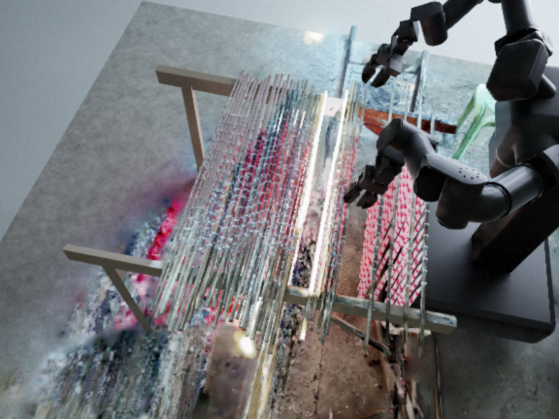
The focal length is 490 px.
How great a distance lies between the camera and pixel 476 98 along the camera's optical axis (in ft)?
7.178

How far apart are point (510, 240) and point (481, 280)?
25.3 centimetres

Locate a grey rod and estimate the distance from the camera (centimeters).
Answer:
(344, 231), 148.8 centimeters

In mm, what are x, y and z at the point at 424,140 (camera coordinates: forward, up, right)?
(1156, 168, 351)

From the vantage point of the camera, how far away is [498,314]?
180.5cm

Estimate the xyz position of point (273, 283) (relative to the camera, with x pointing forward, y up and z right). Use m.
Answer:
(1.391, -0.212, -0.018)

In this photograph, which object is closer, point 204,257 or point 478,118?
point 204,257

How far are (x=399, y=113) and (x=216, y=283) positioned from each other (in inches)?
36.22

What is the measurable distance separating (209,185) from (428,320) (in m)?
0.785

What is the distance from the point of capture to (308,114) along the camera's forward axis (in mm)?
1738

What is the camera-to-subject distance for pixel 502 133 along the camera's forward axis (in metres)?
1.289

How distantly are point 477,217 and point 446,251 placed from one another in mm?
994

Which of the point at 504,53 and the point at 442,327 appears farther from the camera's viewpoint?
the point at 442,327

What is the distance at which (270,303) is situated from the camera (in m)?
1.341

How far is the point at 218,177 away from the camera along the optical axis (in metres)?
1.589

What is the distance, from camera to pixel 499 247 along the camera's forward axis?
175.2 centimetres

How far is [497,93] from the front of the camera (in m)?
1.181

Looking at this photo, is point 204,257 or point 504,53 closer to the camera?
point 504,53

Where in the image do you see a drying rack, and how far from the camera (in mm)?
(128, 263), 1413 mm
